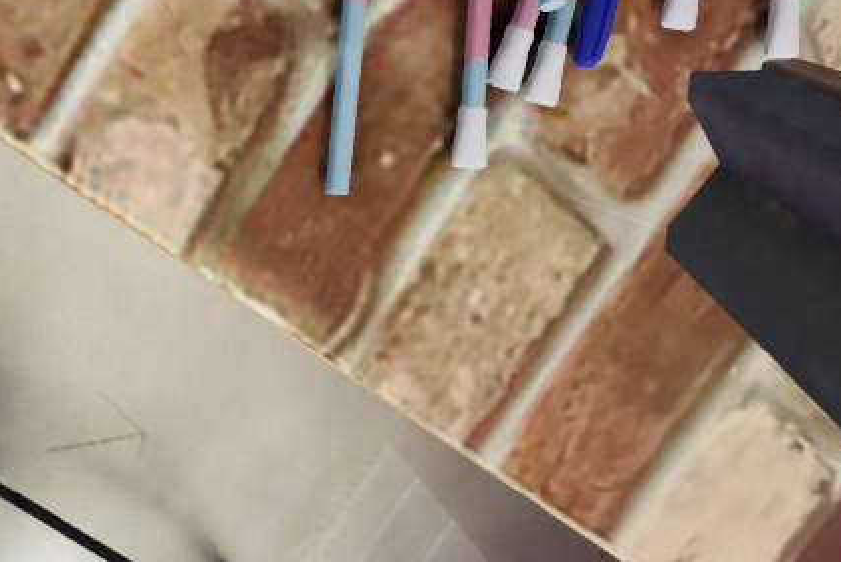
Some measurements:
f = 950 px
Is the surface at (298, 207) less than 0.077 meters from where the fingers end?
No
